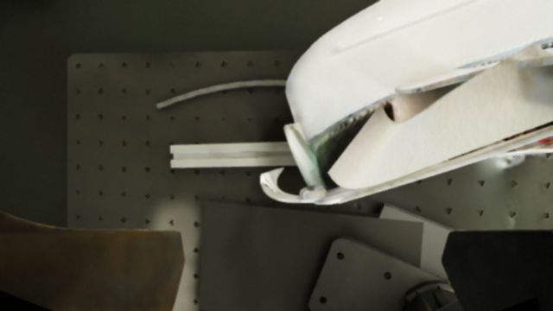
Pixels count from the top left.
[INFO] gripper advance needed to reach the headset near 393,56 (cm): 16.1
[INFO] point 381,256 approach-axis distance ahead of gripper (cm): 15.9
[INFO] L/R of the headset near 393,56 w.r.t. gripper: right
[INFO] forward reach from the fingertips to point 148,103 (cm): 29.1
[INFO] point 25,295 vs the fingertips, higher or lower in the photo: lower
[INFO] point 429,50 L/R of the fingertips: right
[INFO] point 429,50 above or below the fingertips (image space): above
